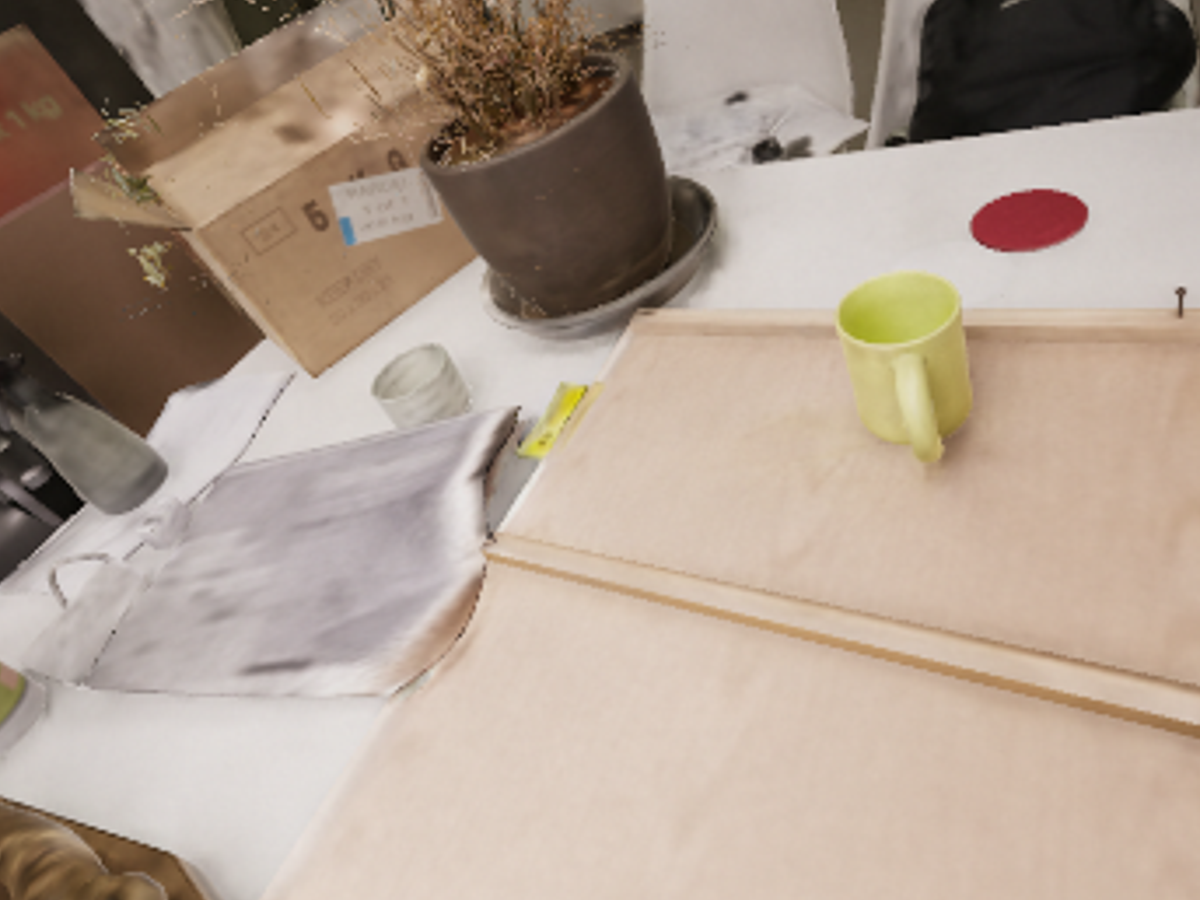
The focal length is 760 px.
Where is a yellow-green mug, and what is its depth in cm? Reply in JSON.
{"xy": [921, 320], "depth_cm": 53.5}
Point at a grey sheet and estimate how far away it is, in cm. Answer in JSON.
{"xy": [327, 530], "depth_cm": 67.7}
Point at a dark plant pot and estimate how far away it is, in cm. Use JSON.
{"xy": [519, 141], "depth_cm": 71.7}
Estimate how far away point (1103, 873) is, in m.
0.33
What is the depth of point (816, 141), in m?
1.43
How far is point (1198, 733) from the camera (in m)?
0.34
